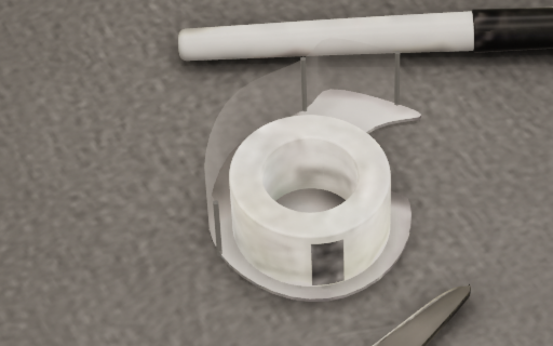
Q1. I want to know how far the small clear tape roll at (321, 177) is from the camera. Answer in a sentence.
A1. The small clear tape roll at (321, 177) has a depth from the camera of 60.8 centimeters.

Q2. Give me the range from the camera to pixel (459, 184). Answer in a sentence.
A2. In camera coordinates, pixel (459, 184) has a depth of 61.4 centimeters.

Q3. How far off is pixel (296, 207) from whoever took this picture? Answer in a sentence.
A3. Seen from the camera, pixel (296, 207) lies at a depth of 60.8 centimeters.

